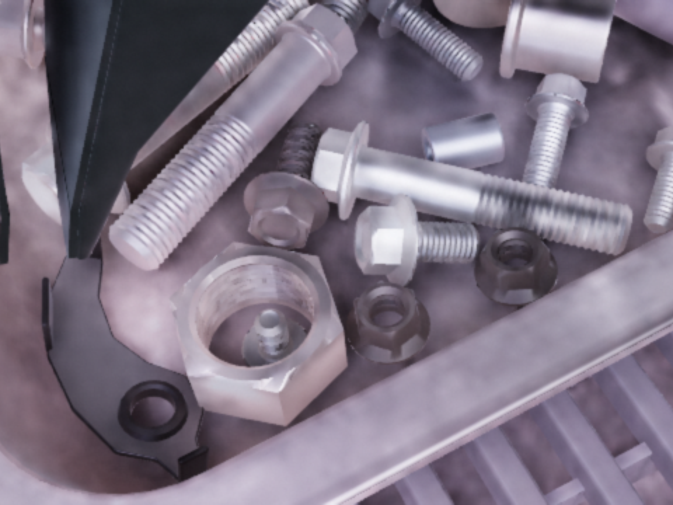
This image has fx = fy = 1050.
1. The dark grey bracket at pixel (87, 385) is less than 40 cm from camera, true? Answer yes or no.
Yes
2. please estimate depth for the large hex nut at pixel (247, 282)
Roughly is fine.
17 cm
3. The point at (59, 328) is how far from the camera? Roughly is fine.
17 cm
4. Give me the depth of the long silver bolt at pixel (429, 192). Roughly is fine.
18 cm
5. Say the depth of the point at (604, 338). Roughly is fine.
14 cm
